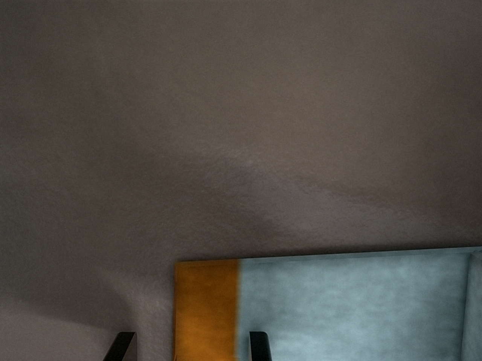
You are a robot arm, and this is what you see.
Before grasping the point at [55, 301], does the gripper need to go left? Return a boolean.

True

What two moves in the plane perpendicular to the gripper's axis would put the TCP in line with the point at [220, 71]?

Right: 0.4 in; up: 3.8 in

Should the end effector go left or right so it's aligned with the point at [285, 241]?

Right

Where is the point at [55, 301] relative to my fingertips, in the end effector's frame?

Left: 1.9 in; up: 0.7 in; forward: 0.3 in

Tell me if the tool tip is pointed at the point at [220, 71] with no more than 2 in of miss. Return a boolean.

False

